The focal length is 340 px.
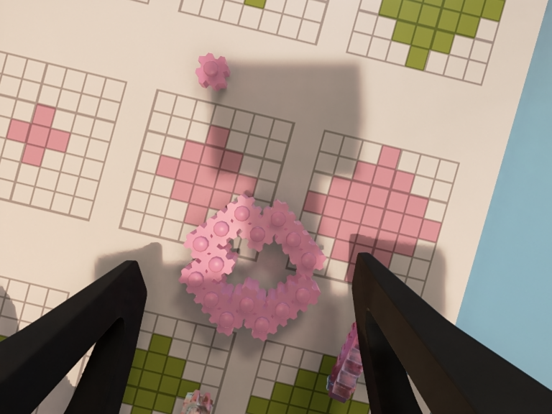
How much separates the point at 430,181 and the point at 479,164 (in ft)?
0.052

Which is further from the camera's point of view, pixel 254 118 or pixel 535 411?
pixel 254 118

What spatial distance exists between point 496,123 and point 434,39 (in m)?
0.032

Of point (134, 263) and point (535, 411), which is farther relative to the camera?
point (134, 263)

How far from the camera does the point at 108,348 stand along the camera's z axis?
8.2 centimetres

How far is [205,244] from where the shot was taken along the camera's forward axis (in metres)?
0.095

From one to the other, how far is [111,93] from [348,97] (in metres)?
0.073

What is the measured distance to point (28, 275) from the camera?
0.108 m

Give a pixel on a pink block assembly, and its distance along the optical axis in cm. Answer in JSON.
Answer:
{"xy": [213, 297], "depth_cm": 9.6}

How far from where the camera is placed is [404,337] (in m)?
0.060

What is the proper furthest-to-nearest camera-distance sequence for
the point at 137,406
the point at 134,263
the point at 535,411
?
the point at 137,406 → the point at 134,263 → the point at 535,411

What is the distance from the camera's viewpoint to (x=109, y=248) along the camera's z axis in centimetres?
10.8

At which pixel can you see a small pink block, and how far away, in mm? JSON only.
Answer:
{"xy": [210, 73], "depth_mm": 97}

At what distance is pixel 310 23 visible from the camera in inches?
4.05

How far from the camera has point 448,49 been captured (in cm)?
10.3

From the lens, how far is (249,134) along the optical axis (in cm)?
10.5

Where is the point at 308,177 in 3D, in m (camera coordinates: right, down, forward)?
(0.010, -0.009, 0.106)

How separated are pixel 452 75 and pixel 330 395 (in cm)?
10.5

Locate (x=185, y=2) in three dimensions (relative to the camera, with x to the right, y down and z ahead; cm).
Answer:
(-2.8, -6.2, 10.3)
